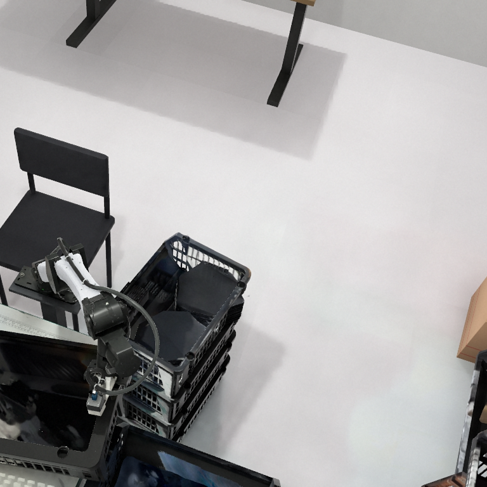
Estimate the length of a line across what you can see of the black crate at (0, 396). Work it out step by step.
True size ≈ 32.6 cm
Edge pixels: (2, 464), (25, 334)
Size in pixels = √((25 - 2)² + (464 - 334)²) = 132 px
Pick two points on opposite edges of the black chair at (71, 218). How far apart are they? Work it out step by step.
True size ≈ 40.4 cm
Edge pixels: (9, 216), (114, 220)
Size in pixels = √((114 - 9)² + (220 - 216)²) = 105 px
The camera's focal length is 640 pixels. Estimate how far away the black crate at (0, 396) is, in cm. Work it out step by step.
Depth = focal length · true size / size in pixels = 640 · 32.6 / 132 = 158.1 cm
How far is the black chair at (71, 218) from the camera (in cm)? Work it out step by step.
Depth = focal length · true size / size in pixels = 640 · 40.4 / 105 = 246.2 cm
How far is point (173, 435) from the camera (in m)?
2.272
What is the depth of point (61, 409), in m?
1.649
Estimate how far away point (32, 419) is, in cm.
163.3
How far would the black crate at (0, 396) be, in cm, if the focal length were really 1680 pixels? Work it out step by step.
Depth = focal length · true size / size in pixels = 1680 · 32.6 / 132 = 414.9 cm
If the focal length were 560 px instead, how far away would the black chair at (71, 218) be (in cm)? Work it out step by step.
Depth = focal length · true size / size in pixels = 560 · 40.4 / 105 = 215.5 cm
